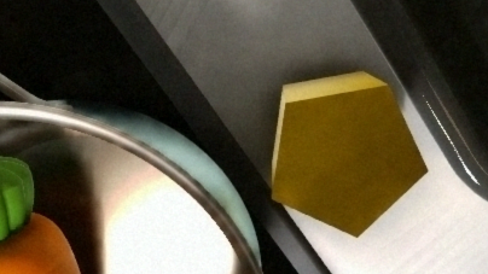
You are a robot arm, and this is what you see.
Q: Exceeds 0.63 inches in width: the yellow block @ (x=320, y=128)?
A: Yes
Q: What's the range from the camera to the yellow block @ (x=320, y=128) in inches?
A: 5.1 inches
